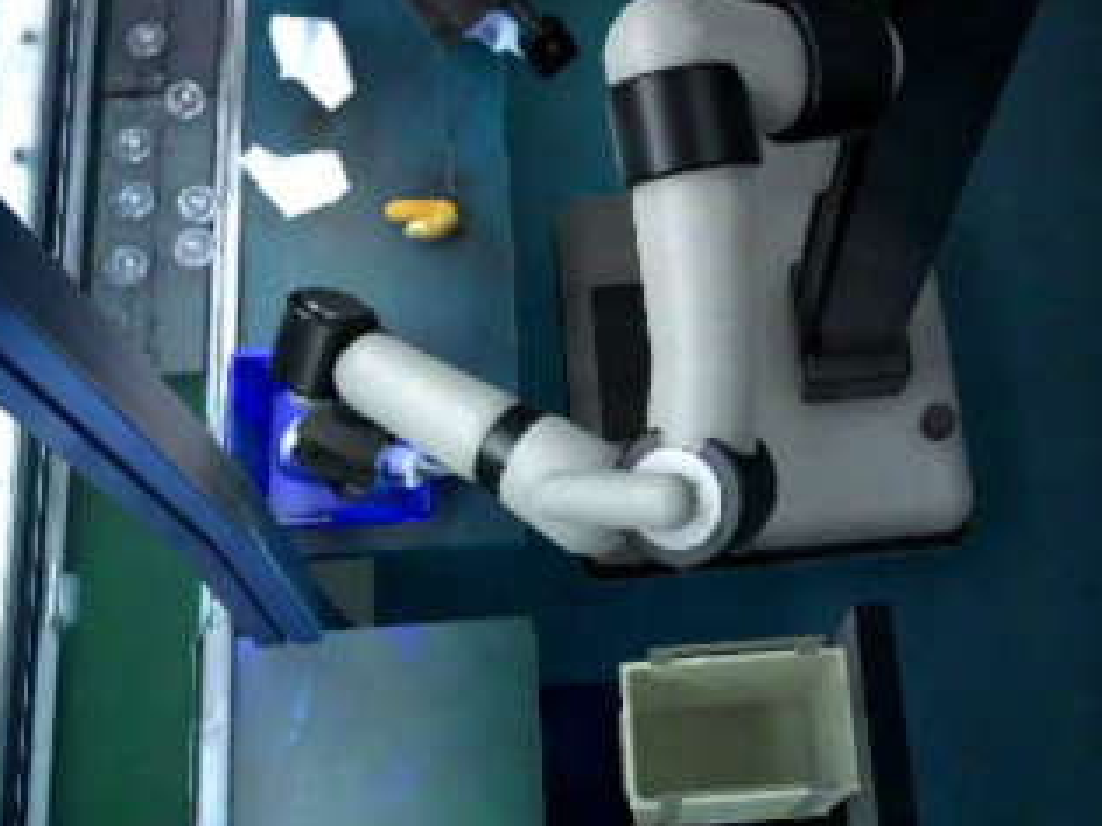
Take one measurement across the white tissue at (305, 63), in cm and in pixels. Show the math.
True size ≈ 6.2 cm
Edge pixels: (280, 70), (345, 53)
Apparent size = √((345 − 280)² + (70 − 53)²) = 67 px
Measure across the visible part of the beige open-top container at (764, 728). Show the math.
True size ≈ 19.1 cm
Edge pixels: (619, 740), (853, 722)
Apparent size = √((853 − 619)² + (740 − 722)²) = 235 px
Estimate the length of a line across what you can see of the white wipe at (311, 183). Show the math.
True size ≈ 8.5 cm
Edge pixels: (256, 181), (349, 185)
Apparent size = √((349 − 256)² + (185 − 181)²) = 93 px
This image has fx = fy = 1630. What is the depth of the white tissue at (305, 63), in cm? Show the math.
Depth = focal length × true size ÷ apparent size = 1630 × 6.2 ÷ 67 = 150.8 cm
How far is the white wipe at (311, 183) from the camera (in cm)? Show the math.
Depth = focal length × true size ÷ apparent size = 1630 × 8.5 ÷ 93 = 149.0 cm
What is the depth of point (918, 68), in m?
1.272
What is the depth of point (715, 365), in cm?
96.3
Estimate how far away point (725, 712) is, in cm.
158.7
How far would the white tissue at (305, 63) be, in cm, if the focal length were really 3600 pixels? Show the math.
Depth = focal length × true size ÷ apparent size = 3600 × 6.2 ÷ 67 = 333.1 cm
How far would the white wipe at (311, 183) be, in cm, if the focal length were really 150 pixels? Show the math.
Depth = focal length × true size ÷ apparent size = 150 × 8.5 ÷ 93 = 13.7 cm
